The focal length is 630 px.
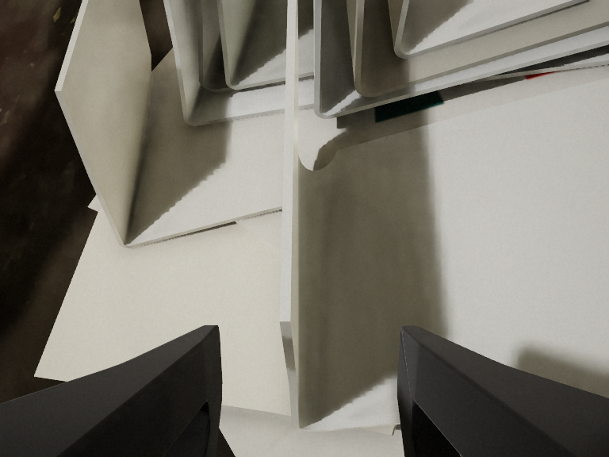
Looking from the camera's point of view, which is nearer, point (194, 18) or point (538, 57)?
point (538, 57)

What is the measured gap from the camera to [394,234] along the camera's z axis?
20.7cm

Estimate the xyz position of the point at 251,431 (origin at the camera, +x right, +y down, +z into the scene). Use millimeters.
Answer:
(-19, 71, 223)

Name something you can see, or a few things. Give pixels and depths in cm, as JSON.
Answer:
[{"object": "folded qr stand", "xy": [369, 34], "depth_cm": 23.8}]

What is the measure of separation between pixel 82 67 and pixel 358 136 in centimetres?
9.9

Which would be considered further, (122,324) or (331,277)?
(122,324)

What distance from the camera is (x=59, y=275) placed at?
327 mm

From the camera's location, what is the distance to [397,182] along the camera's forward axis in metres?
0.216

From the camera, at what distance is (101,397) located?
0.061 meters

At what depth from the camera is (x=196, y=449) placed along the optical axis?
96 mm

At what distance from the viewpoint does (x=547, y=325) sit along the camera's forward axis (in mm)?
174

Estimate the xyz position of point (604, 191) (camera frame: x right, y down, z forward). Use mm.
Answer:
(87, -11, 184)

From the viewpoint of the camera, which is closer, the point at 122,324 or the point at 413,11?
the point at 413,11

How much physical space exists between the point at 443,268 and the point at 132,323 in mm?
126

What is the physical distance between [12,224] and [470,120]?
0.269m

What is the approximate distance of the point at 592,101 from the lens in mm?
199

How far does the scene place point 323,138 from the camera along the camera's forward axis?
0.801 feet

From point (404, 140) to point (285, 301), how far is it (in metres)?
0.123
